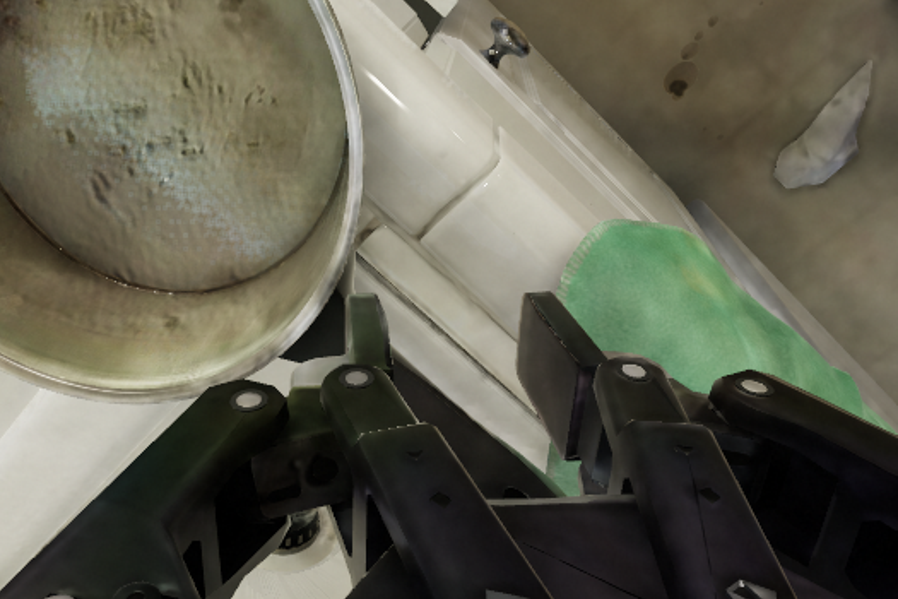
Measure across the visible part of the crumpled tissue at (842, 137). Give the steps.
Physical span ~ 8.1 cm
Edges: (818, 114), (858, 152)
Apparent span = sqrt((858 - 818)**2 + (152 - 114)**2) = 55 px
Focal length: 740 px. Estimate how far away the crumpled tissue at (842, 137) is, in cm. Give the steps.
Distance = focal length * physical span / apparent span = 740 * 8.1 / 55 = 109.0 cm
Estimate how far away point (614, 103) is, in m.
1.078
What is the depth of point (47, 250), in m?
0.269
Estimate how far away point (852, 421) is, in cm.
11.4
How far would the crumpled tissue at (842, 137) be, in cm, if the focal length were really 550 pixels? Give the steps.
Distance = focal length * physical span / apparent span = 550 * 8.1 / 55 = 81.0 cm
